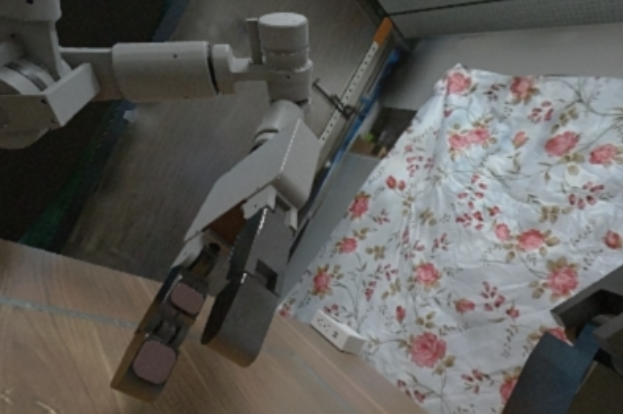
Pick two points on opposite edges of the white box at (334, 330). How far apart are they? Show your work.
True size ≈ 15.1 cm
Endpoints: (314, 316), (360, 350)
Size in pixels = sqrt((360 - 314)^2 + (350 - 316)^2) = 57 px
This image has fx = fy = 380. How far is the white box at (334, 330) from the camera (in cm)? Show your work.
Distance = focal length * true size / size in pixels = 380 * 15.1 / 57 = 100.7 cm
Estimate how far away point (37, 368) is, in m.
0.351
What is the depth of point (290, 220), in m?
0.344
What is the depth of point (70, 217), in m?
1.605
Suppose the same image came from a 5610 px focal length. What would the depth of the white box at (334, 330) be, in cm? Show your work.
Distance = focal length * true size / size in pixels = 5610 * 15.1 / 57 = 1486.2 cm
